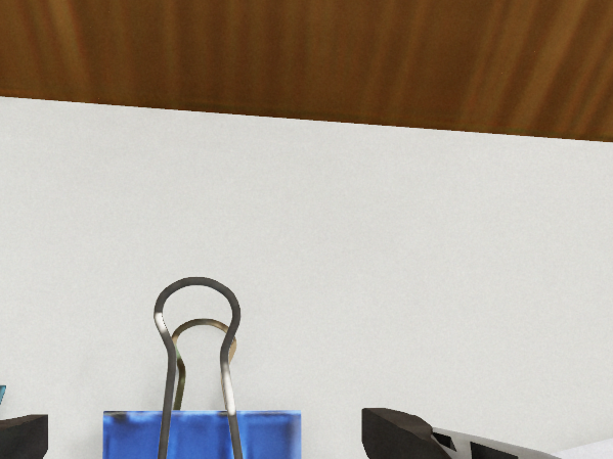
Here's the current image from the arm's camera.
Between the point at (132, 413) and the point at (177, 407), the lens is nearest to the point at (132, 413).
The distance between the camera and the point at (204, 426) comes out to 13.6 centimetres.
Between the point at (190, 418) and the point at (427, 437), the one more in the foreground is the point at (427, 437).
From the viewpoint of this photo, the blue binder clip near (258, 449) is 13.8 centimetres away.
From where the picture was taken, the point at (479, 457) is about 9.3 centimetres away.
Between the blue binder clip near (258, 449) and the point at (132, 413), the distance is 3.4 centimetres.
